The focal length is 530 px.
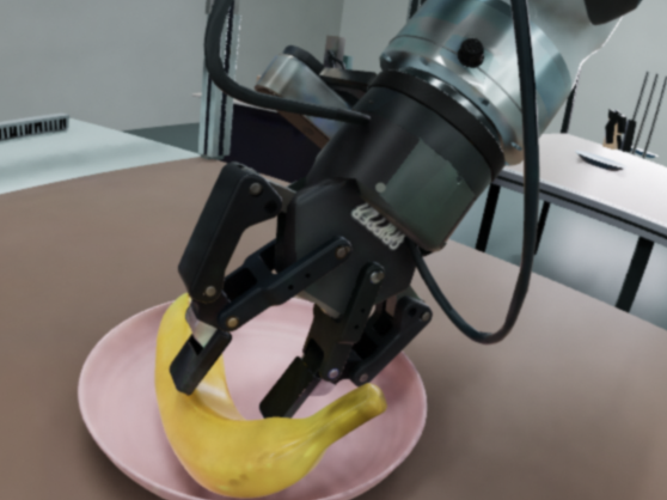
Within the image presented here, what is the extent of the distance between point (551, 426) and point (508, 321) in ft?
0.609

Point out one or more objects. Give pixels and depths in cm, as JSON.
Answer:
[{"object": "yellow banana", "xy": [233, 449], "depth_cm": 20.5}]

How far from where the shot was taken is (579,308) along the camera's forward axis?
509 millimetres

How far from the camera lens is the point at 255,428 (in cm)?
20.8

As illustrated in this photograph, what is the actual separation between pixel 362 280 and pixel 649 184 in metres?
1.688

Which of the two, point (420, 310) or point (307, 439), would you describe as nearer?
point (307, 439)

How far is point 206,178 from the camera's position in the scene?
762mm

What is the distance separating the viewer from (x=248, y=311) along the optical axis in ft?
0.747

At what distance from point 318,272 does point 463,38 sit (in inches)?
4.79

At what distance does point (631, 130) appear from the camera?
1.763 metres

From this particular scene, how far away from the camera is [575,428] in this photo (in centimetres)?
32.0

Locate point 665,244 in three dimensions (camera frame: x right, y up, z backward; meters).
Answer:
(0.696, 0.030, -0.957)

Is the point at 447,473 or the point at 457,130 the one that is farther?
the point at 447,473

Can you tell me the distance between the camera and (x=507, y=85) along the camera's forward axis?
0.695ft

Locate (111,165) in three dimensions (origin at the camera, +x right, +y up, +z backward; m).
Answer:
(-0.376, 0.151, -0.838)

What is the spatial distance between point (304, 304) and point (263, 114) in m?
1.375

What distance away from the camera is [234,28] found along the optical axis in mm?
797

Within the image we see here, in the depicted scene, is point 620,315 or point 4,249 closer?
point 4,249
